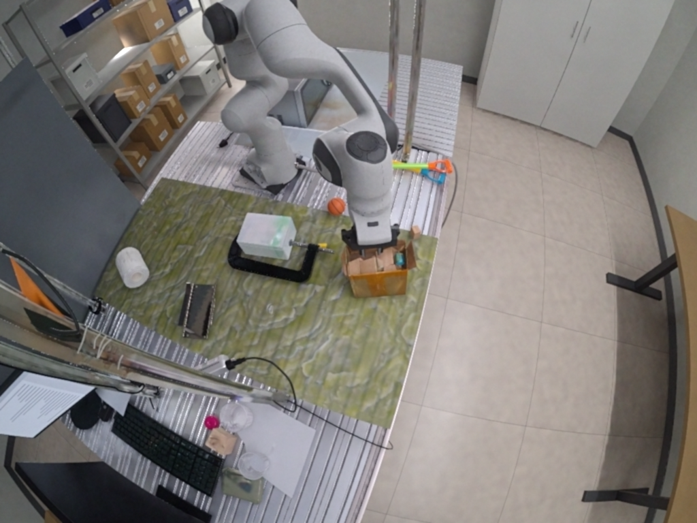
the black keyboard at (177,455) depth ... 28.8 in
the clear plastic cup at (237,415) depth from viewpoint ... 31.5 in
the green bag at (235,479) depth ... 27.5 in
